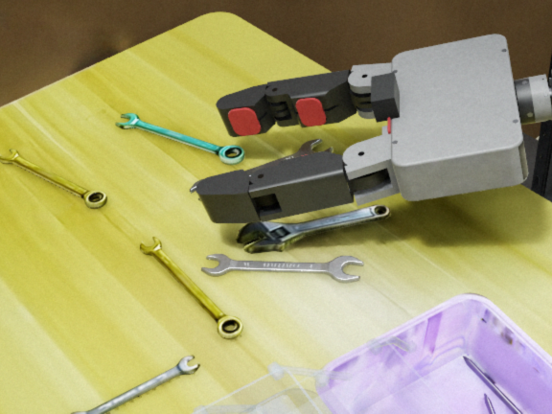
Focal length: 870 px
Input: Give me the depth of the green ratcheting wrench near (226, 159).
[1] 95 cm [2] 205 cm [3] 20 cm [4] 44 cm
Output: 1
Input: Is the distance from the camera to the small silver open-end wrench near (107, 406) greater than the distance to the surface at (120, 126)?
[1] Yes [2] No
Output: 2
Input: So which is further, the surface at (238, 56) or the gold ratcheting wrench near (222, 322)?
[1] the surface at (238, 56) [2] the gold ratcheting wrench near (222, 322)
Output: 1
Input: Compare the depth of the surface at (203, 18) and the silver adjustable wrench near (283, 240); which is closer to the camera?
[1] the surface at (203, 18) [2] the silver adjustable wrench near (283, 240)
Output: 2
Input: What is the depth value of the surface at (396, 264)?
[1] 42 cm [2] 163 cm [3] 83 cm
Output: 3
Input: Could you estimate how far the surface at (149, 212) is from the camera?
[1] 182 cm [2] 721 cm [3] 91 cm [4] 362 cm
Output: 3
